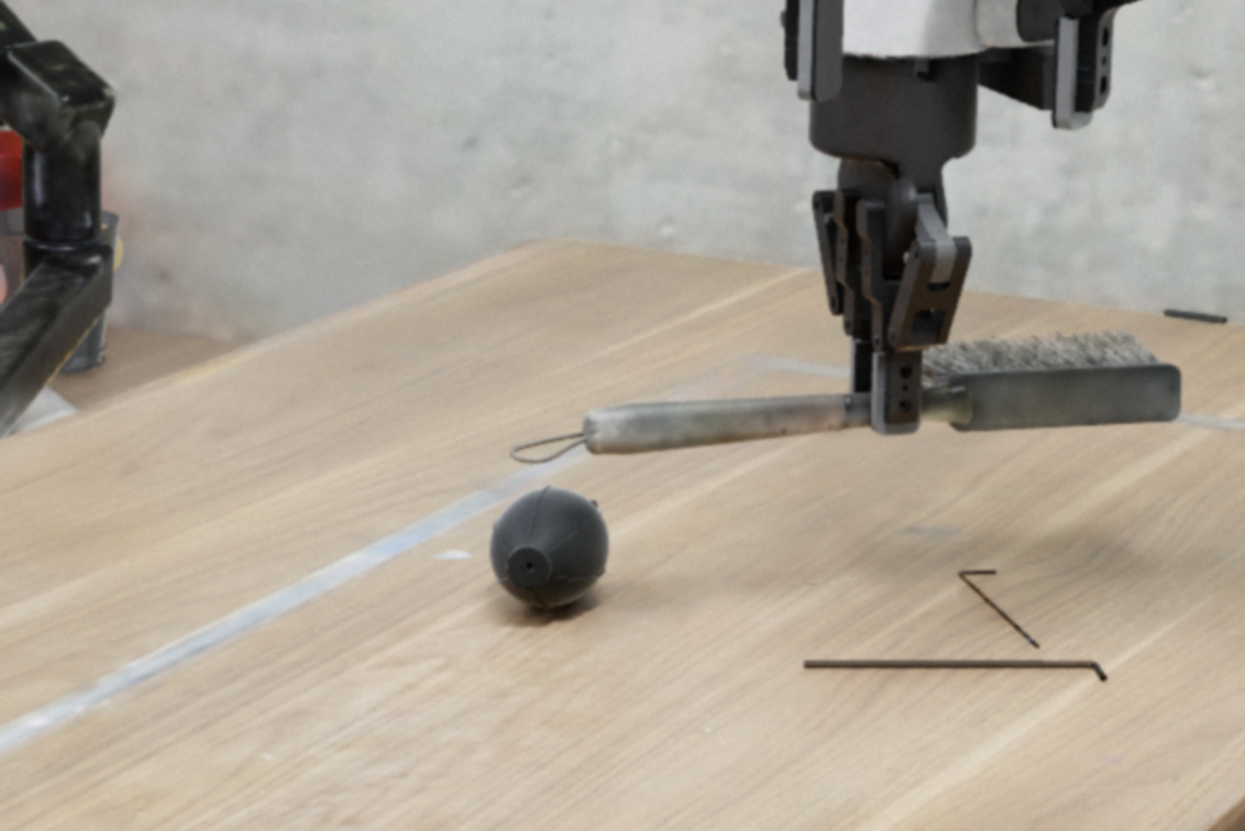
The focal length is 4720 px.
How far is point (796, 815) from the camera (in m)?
1.851
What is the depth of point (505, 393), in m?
2.492
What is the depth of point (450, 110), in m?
2.908
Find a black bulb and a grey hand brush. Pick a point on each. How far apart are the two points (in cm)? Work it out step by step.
Black bulb: pixel (534, 531), depth ≈ 208.0 cm
Grey hand brush: pixel (1123, 371), depth ≈ 216.7 cm
Gap across the image ≈ 27.1 cm
Depth gap = 216.7 − 208.0 = 8.7 cm
Total distance = √(gap across the image² + depth gap²) = √(27.1² + 8.7²) = 28.5 cm
